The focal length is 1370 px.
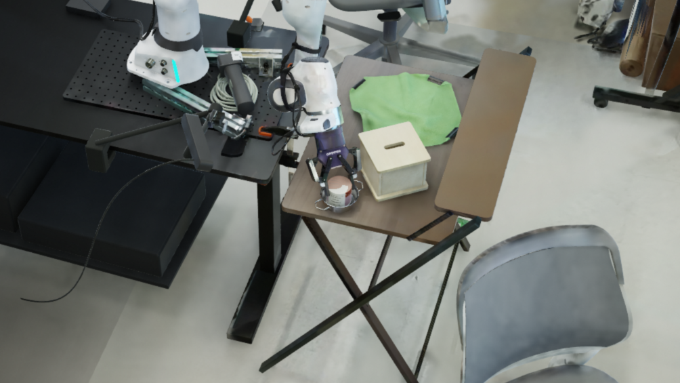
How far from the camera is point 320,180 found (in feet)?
11.49

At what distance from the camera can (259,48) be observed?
393.8 centimetres

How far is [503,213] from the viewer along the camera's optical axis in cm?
449.3

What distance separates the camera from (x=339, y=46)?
5073mm

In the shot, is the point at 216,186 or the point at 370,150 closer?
the point at 370,150

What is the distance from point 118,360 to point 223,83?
0.92 metres

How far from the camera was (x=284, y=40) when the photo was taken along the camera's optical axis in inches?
156.09

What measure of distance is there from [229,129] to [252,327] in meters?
0.74

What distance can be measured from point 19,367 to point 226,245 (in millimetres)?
757

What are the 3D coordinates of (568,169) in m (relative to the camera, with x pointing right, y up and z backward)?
(0.772, 0.076, -4.633)

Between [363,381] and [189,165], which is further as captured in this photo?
[363,381]

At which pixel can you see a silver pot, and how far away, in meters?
(337, 209), 3.525 meters

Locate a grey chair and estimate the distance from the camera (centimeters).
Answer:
(538, 290), 328.4 centimeters

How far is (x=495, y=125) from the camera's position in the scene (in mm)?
3590

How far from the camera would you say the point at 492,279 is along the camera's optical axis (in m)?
3.20

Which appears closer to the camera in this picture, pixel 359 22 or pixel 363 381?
pixel 363 381

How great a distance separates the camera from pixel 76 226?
4084 mm

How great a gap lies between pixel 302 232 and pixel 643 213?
3.674 ft

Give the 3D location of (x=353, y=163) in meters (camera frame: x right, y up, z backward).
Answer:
(0.035, 0.074, -3.662)

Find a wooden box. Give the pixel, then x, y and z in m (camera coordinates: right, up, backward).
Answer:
(387,154), at (0.121, 0.094, -3.530)
